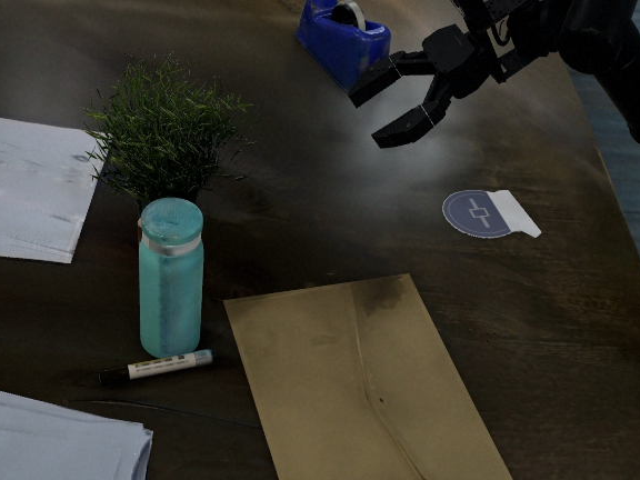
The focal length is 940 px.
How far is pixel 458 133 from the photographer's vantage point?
59.39 inches

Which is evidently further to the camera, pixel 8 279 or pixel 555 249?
pixel 555 249

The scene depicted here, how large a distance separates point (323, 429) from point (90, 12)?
0.940 metres

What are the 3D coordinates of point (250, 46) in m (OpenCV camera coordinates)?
(-0.120, -0.336, 1.625)

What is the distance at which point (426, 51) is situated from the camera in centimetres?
122.3

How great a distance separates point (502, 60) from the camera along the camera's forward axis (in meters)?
1.249

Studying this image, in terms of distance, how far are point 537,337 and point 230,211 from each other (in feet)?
1.471

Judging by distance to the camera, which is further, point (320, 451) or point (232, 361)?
point (232, 361)

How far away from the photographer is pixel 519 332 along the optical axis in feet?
3.932

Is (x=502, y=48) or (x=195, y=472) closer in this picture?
(x=195, y=472)

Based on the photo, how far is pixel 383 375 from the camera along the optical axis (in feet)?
3.657

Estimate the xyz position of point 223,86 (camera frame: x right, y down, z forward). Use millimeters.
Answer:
(-156, -250, 1526)

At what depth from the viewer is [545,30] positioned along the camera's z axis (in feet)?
3.827

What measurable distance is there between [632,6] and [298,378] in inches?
24.22

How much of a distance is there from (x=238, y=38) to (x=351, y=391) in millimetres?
782

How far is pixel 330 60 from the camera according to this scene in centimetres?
157.3

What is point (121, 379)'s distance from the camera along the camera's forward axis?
41.78 inches
